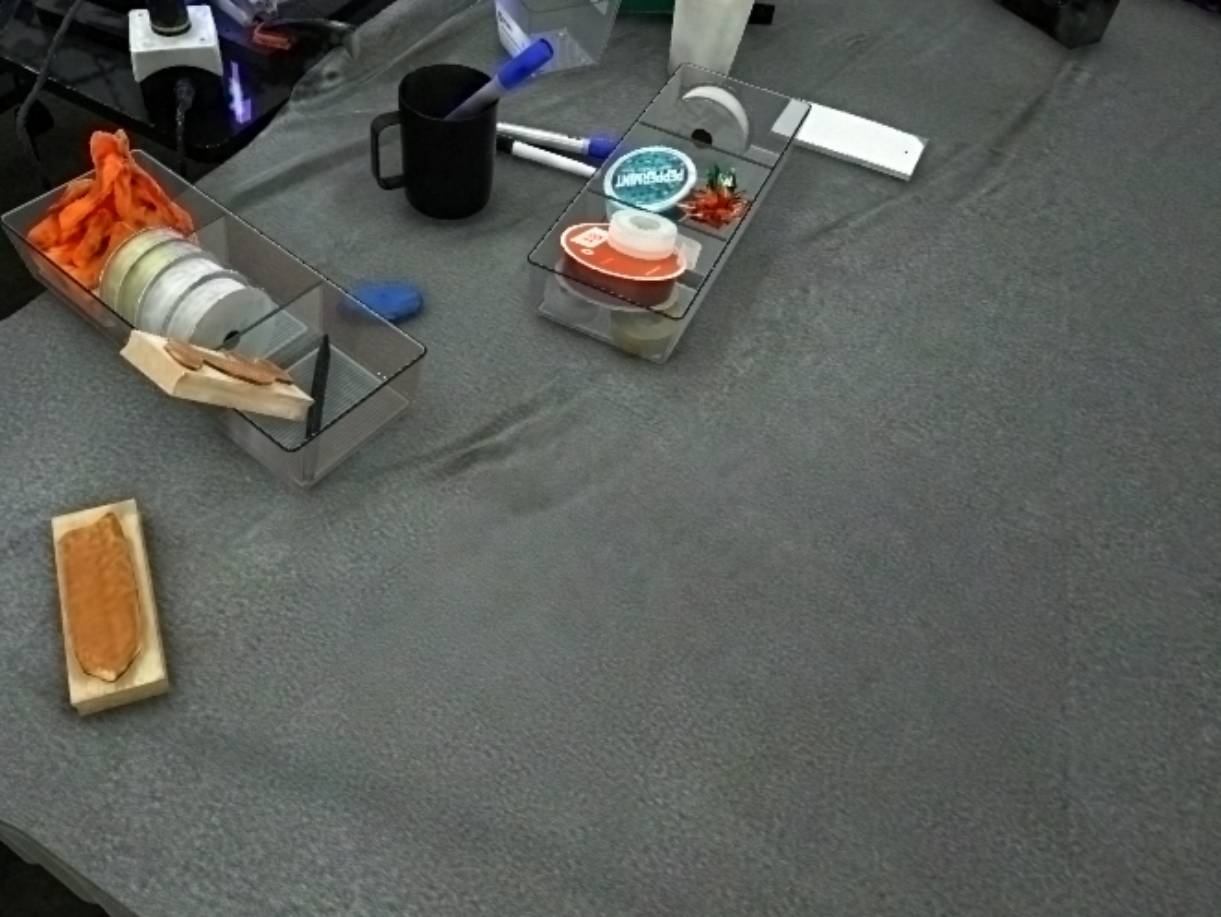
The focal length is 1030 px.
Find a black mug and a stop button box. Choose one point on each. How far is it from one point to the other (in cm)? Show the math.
Black mug: pixel (430, 181), depth ≈ 85.5 cm
Stop button box: pixel (174, 54), depth ≈ 92.8 cm
Gap in the image plane ≈ 27.3 cm
Depth gap = 92.8 − 85.5 = 7.3 cm
Straight-line distance = √(gap in the image plane² + depth gap²) = √(27.3² + 7.3²) = 28.3 cm
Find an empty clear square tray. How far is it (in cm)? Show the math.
Position in the image: (591, 4)
Edges: (498, 23), (619, 3)
Size in pixels = √((619 − 498)² + (23 − 3)²) = 123 px
True size ≈ 12.8 cm
Depth = focal length × true size / size in pixels = 1030 × 12.8 / 123 = 107.2 cm
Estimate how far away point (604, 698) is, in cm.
62.4
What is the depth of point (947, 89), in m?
1.08
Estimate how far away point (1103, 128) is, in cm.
105.0
